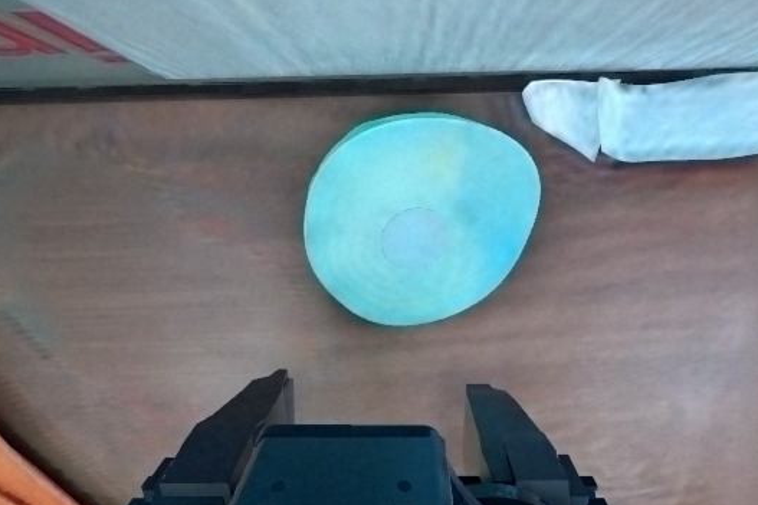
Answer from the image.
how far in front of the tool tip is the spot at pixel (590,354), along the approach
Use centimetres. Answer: 2.7 centimetres or so.
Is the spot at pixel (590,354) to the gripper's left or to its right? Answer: I'd say right.
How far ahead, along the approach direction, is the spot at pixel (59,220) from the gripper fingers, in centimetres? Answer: 2.9 centimetres more.
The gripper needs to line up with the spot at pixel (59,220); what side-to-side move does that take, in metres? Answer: Should be 0.102 metres to the left.
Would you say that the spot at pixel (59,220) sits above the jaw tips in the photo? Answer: Yes.
